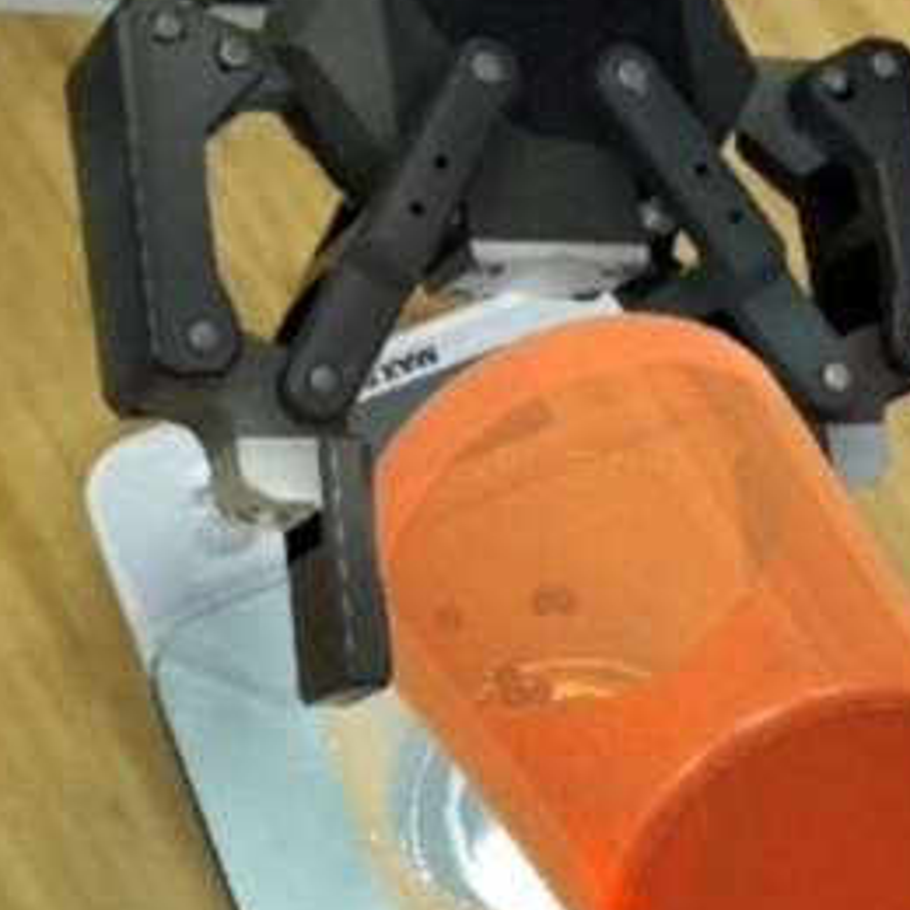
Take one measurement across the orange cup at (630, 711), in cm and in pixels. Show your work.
Actual size ~ 6.4 cm
Edges: (487, 807), (878, 546)
Size in the image = sqrt((878 - 487)**2 + (807 - 546)**2) = 470 px
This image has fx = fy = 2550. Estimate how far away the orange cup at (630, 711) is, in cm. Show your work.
Depth = focal length * actual size / size in the image = 2550 * 6.4 / 470 = 34.7 cm
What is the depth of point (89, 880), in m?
0.56
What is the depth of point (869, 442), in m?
0.41
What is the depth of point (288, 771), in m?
0.54
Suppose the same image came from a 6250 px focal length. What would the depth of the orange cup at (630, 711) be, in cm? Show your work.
Depth = focal length * actual size / size in the image = 6250 * 6.4 / 470 = 85.1 cm
